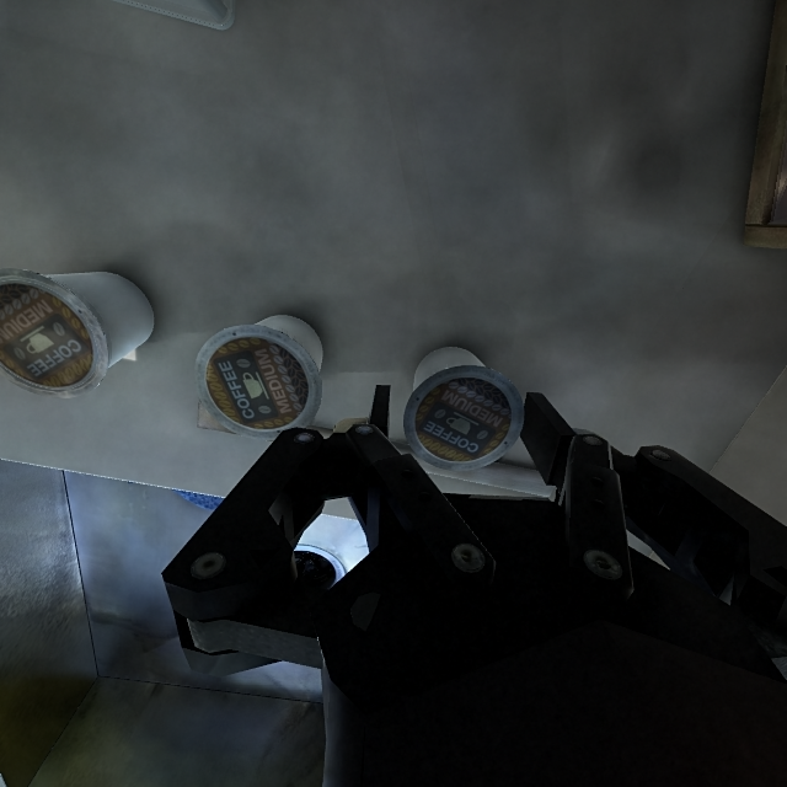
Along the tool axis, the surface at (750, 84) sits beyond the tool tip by 1.2 in.
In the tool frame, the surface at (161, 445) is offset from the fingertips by 6.3 in to the left, 1.6 in down and 1.1 in forward.
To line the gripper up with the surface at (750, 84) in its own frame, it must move 4.9 in up.
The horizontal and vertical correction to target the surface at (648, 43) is 2.7 in to the right and 5.4 in up.
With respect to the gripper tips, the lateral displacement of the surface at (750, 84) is 4.4 in to the right.
